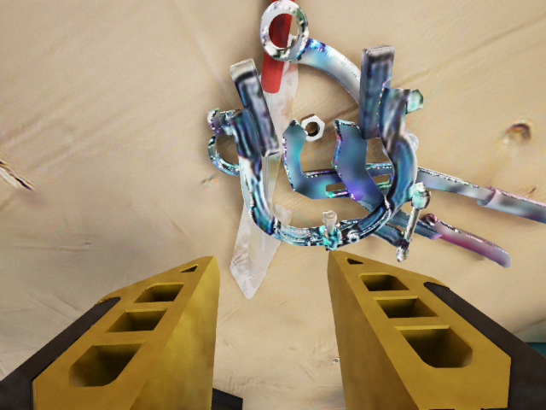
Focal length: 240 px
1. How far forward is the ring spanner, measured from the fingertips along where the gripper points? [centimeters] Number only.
7.1
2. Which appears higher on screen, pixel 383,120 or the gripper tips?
Pixel 383,120.
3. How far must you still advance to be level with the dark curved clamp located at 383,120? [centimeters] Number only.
5.7
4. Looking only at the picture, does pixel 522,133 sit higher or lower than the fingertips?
Higher.
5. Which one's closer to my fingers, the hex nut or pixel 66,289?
hex nut
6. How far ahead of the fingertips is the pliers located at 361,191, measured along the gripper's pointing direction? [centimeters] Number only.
6.5
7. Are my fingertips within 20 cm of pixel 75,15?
Yes.
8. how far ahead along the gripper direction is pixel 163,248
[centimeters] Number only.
8.0
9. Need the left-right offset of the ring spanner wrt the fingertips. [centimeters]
1.9 right
